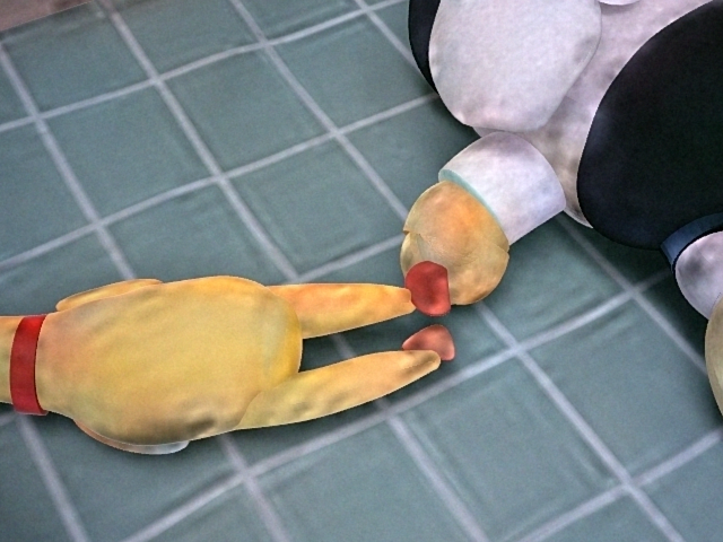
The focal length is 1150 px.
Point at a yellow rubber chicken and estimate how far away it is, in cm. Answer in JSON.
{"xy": [107, 369], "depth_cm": 25.3}
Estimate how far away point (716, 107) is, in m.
0.27
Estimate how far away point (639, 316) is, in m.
0.31
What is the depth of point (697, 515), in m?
0.27
